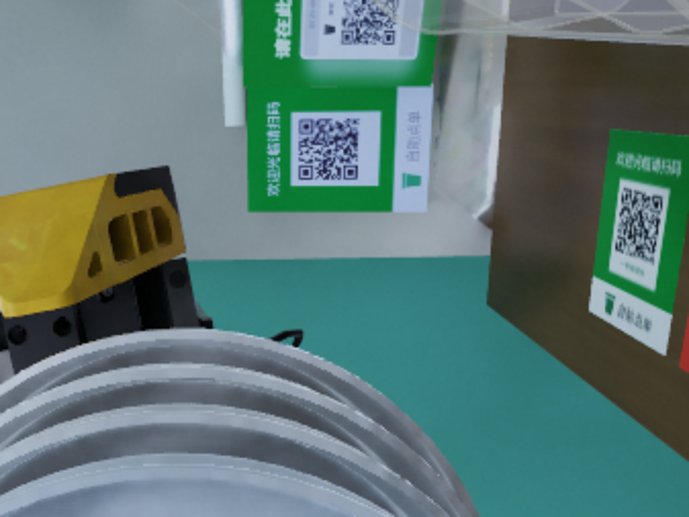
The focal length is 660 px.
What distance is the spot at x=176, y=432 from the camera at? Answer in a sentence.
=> The spot at x=176, y=432 has a depth from the camera of 8.4 cm.
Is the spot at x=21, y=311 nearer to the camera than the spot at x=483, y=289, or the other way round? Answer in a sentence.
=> In the depth comparison of the spot at x=483, y=289 and the spot at x=21, y=311, the closer one is the spot at x=21, y=311.
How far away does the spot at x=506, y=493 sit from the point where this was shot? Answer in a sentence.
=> The spot at x=506, y=493 lies at roughly 169.6 cm from the camera.
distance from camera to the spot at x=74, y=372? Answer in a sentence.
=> Seen from the camera, the spot at x=74, y=372 lies at a depth of 9.4 cm.
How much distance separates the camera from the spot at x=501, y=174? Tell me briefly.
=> The depth of the spot at x=501, y=174 is 62.1 cm.
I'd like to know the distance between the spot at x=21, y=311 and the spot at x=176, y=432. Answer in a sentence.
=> Taking depth into account, the spot at x=21, y=311 and the spot at x=176, y=432 are 6.0 cm apart.
